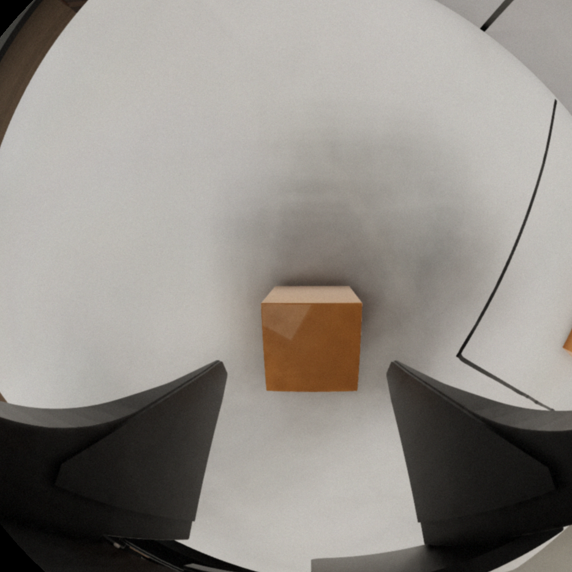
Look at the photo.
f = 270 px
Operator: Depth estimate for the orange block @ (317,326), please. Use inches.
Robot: 4.2in
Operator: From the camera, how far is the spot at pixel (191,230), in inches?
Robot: 5.7in
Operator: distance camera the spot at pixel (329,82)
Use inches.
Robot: 4.8in
